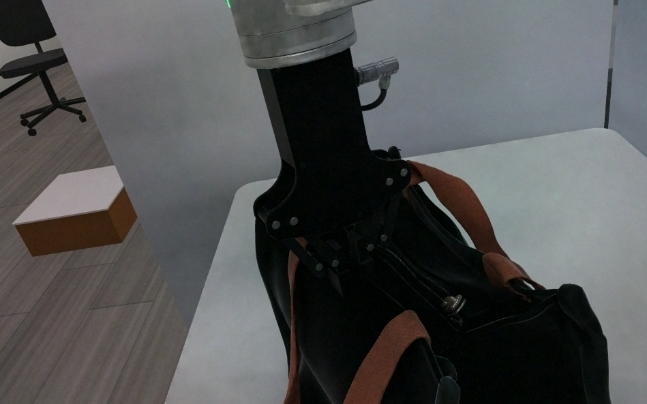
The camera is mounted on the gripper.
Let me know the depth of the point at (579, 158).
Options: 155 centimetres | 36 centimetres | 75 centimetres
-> 75 centimetres
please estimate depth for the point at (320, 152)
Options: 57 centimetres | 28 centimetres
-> 28 centimetres
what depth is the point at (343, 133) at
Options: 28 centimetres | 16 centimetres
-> 28 centimetres
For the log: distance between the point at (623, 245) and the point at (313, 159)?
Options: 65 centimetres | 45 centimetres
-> 45 centimetres
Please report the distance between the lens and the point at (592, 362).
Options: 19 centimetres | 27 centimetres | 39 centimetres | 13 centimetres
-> 27 centimetres
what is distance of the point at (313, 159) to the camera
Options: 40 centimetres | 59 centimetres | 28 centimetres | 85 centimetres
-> 28 centimetres
